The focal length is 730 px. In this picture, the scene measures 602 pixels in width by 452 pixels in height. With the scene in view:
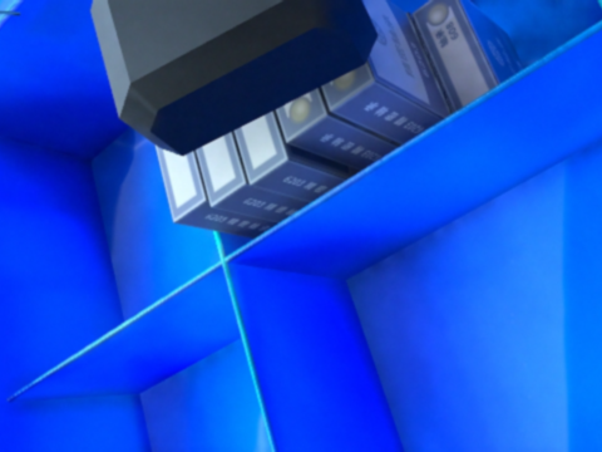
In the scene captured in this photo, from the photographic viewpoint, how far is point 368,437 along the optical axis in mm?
257

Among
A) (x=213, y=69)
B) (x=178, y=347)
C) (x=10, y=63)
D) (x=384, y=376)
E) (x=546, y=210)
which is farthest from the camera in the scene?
(x=10, y=63)

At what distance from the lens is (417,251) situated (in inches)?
10.98

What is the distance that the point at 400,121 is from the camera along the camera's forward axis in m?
0.214

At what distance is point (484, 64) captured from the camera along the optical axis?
0.222 m

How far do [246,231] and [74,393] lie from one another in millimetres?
136

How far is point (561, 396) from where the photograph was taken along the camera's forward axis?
23.8cm

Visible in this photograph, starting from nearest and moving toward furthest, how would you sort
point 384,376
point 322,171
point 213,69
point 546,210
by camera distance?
point 213,69 → point 322,171 → point 546,210 → point 384,376

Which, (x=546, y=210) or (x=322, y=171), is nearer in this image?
(x=322, y=171)

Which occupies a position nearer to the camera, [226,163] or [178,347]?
[226,163]

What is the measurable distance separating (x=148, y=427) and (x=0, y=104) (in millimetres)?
175

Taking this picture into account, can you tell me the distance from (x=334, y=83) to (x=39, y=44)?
0.621ft

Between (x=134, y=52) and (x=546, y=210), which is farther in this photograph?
(x=546, y=210)

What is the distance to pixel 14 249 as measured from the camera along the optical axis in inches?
13.83

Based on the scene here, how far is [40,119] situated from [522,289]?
0.842ft

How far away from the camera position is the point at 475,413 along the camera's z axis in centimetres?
25.5

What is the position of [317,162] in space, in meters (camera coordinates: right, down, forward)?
(0.005, -0.019, 0.217)

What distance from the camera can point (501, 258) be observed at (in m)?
0.258

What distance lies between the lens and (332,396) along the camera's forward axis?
25.3 centimetres

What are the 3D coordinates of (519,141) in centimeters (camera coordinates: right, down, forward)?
(6.7, -2.6, 22.5)

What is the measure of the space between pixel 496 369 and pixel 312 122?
0.114m

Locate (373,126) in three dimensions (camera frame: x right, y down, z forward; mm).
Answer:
(21, -29, 212)
